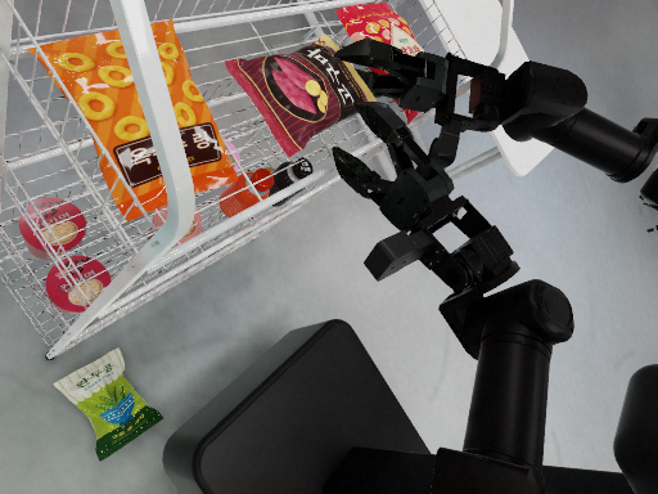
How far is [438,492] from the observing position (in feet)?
1.255

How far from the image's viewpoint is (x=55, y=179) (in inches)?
47.92

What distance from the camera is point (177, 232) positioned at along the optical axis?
1.131ft

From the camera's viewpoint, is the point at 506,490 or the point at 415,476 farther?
the point at 415,476

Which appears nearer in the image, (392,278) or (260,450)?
(260,450)

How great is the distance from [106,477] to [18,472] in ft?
0.618

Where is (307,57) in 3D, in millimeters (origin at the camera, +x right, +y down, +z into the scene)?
(-30, -269, 626)

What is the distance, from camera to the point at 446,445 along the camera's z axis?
6.016 feet

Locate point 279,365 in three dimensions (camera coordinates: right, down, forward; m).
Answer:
(-0.128, 0.308, 1.141)

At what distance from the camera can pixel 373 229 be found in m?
1.932

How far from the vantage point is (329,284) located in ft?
5.569

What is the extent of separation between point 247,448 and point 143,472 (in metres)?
0.347

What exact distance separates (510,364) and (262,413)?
746 millimetres

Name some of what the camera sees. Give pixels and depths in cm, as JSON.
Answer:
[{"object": "white wire rack", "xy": [180, 225], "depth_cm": 33.9}]

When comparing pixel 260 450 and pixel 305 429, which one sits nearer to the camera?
pixel 260 450

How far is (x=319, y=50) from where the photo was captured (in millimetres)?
642

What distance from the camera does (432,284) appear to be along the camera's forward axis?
6.793ft

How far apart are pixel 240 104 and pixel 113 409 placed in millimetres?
1131
